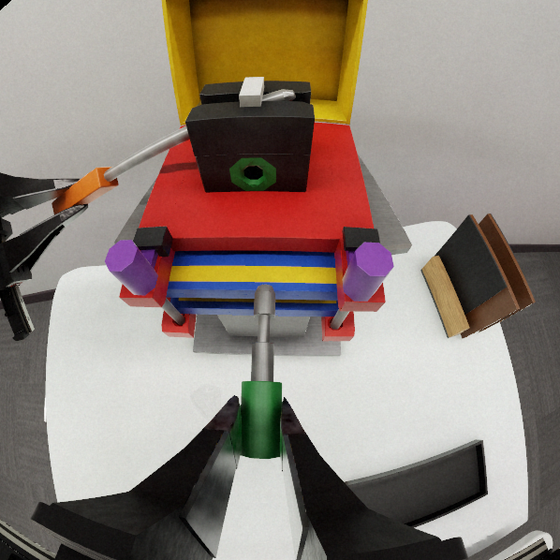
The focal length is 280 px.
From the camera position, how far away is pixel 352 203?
6.12 inches

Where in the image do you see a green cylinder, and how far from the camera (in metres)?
(258, 422), 0.094 metres

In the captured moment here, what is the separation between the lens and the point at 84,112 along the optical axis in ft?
1.416

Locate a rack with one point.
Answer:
(451, 307)

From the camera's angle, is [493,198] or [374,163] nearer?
[374,163]

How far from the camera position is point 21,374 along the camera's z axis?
917mm

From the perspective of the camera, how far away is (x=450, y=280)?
339 mm

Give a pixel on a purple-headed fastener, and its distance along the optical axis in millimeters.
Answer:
[125,265], 107 millimeters

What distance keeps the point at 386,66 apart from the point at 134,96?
1.696ft

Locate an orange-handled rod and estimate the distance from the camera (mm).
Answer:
(75,197), 169 mm

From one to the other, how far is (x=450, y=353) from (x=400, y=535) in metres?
0.372

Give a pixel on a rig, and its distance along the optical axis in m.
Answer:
(279, 25), 0.167 m

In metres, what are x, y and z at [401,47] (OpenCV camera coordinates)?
(0.237, -0.476, 0.395)

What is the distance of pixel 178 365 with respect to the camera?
32.5 centimetres

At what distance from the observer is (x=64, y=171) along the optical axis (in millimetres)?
547

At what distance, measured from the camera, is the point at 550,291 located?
113.1 cm

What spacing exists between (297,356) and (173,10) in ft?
1.203

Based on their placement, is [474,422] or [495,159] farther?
[495,159]

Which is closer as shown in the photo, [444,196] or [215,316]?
[215,316]

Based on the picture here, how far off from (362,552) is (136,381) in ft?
1.176

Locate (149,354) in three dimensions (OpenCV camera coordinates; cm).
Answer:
(-17.1, 9.4, 33.0)

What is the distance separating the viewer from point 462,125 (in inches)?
22.12
